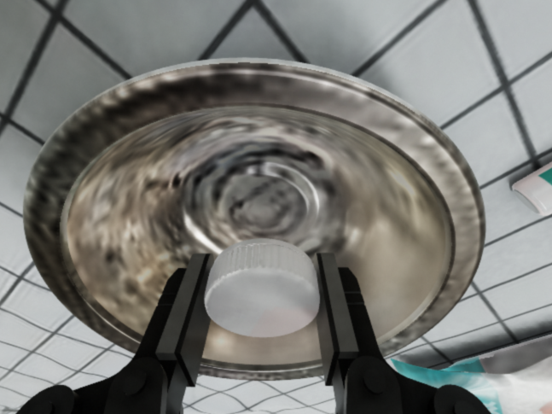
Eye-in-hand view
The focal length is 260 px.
### How far from the camera would you say pixel (102, 353) is? Answer in a sentence.
I'd say 21.2 cm.

### How far from the camera would you say pixel (200, 2) is? Answer in a sentence.
I'd say 7.3 cm.

### How far from the camera would you say pixel (51, 246) is? Answer in a sentence.
I'd say 7.4 cm.

